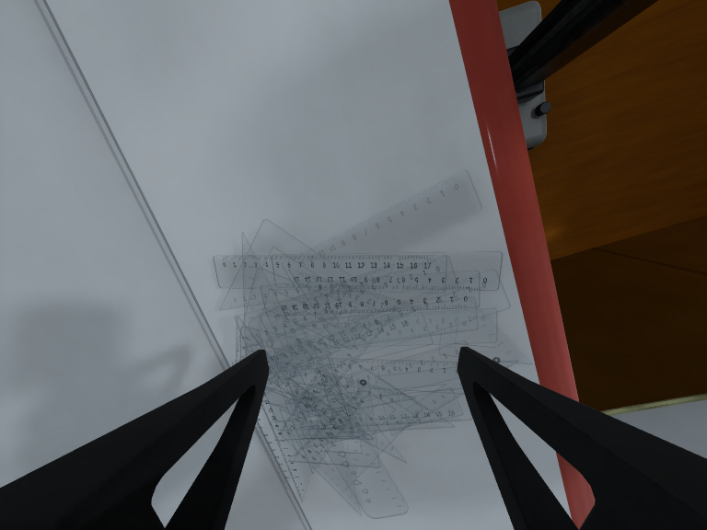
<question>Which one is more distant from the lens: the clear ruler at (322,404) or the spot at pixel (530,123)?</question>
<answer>spot at pixel (530,123)</answer>
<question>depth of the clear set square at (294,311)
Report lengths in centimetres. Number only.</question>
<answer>19.0</answer>
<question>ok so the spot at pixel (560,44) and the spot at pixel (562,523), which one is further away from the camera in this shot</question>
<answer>spot at pixel (560,44)</answer>
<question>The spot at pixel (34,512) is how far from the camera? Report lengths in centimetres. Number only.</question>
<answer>3.8</answer>
